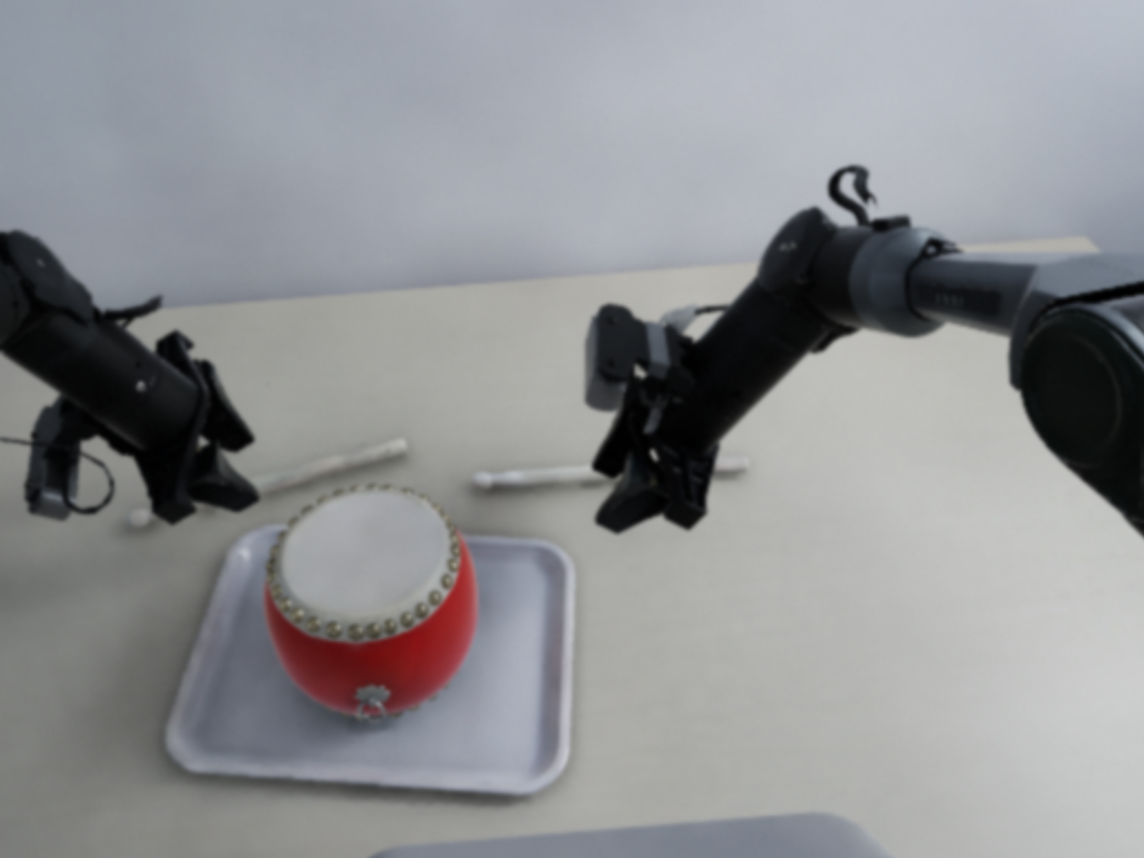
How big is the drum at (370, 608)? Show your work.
True size ≈ 15.0 cm
Edge pixels: (370, 485), (370, 721)
Size in the image = 721 - 485 = 236 px
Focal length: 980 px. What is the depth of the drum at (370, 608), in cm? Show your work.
Depth = focal length * true size / size in the image = 980 * 15.0 / 236 = 62.3 cm
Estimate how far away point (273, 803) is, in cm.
61.3
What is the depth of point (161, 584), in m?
0.736
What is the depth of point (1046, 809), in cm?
60.7
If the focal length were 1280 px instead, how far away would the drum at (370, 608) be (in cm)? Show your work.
Depth = focal length * true size / size in the image = 1280 * 15.0 / 236 = 81.4 cm
